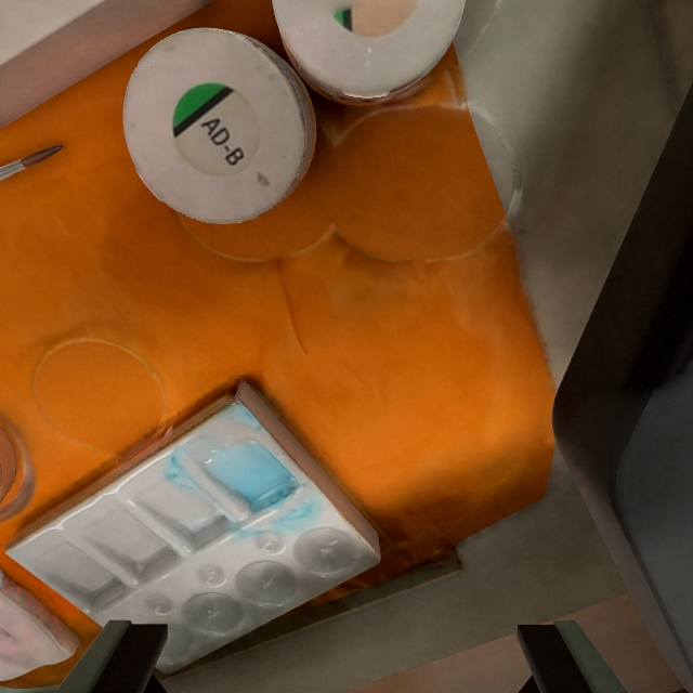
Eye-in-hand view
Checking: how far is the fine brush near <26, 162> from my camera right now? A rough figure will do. It's 21 cm away.
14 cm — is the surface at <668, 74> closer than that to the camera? no
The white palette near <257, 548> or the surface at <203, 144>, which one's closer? The surface at <203, 144> is in front.
